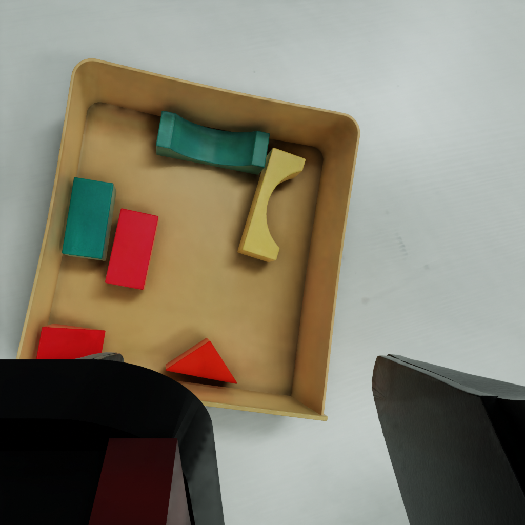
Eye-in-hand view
tool tip to the red rectangular block at x=130, y=239 along axis: 0.185 m
forward distance from the fingertips along the gripper's axis to the yellow arch block at x=256, y=223: 0.206 m
the red triangular block at x=205, y=361 distance along gripper axis: 0.139 m
